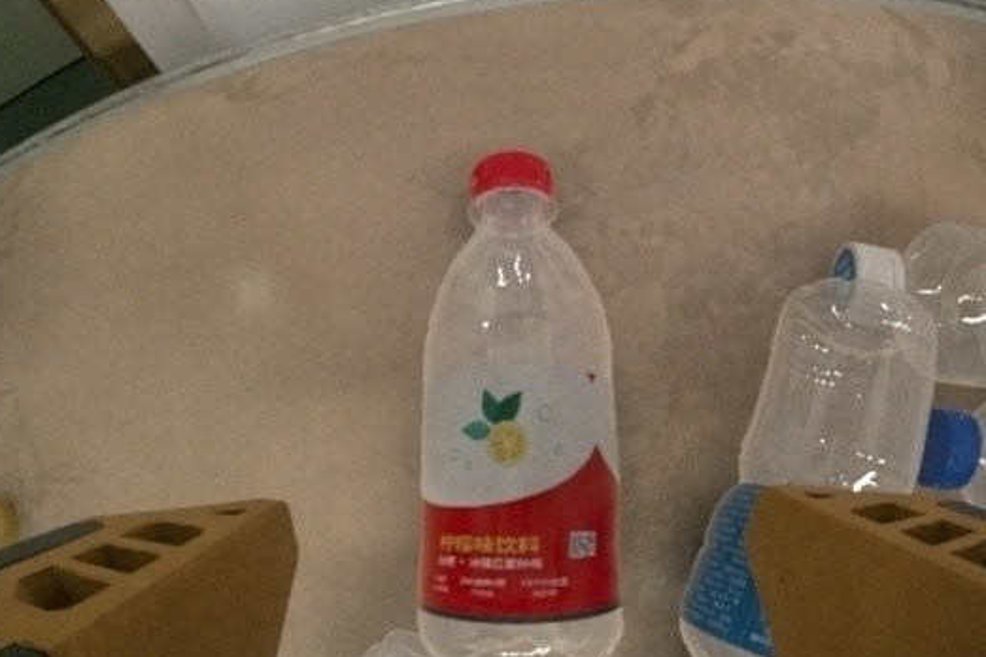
What's the horizontal offset of the clear plastic bottle at pixel <490, 525> from the tool tip in this view? In inches, please. 0.3 left
The point at <682, 372>, relative to the gripper: left side or right side? right
Distance the end effector must still advance to draw even with the clear plastic bottle at pixel <490, 525>? In inches, please. Leave out the unit. 1.2
